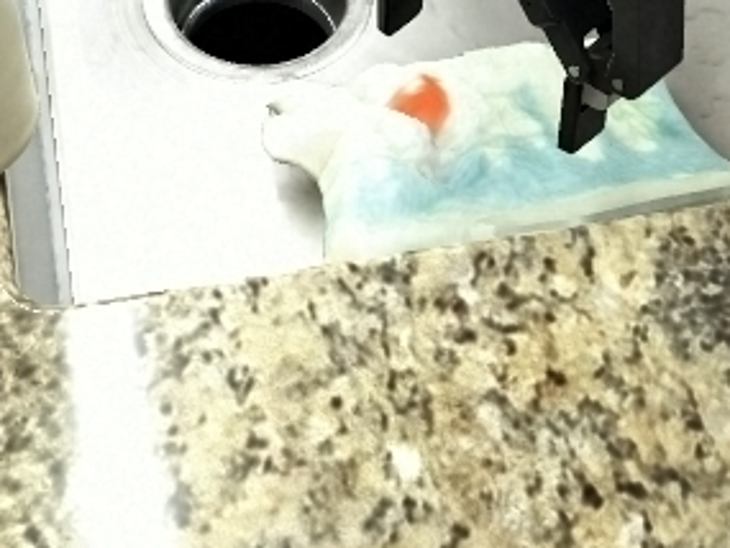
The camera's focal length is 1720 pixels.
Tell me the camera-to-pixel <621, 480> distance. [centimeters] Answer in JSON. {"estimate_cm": 53.2}
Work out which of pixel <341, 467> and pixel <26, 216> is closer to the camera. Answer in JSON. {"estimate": "pixel <341, 467>"}
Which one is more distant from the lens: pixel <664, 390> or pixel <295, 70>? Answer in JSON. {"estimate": "pixel <295, 70>"}
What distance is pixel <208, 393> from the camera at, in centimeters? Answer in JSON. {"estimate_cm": 54.5}
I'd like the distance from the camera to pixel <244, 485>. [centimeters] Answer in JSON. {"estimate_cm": 52.8}
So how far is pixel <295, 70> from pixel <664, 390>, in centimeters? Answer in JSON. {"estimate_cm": 33.3}
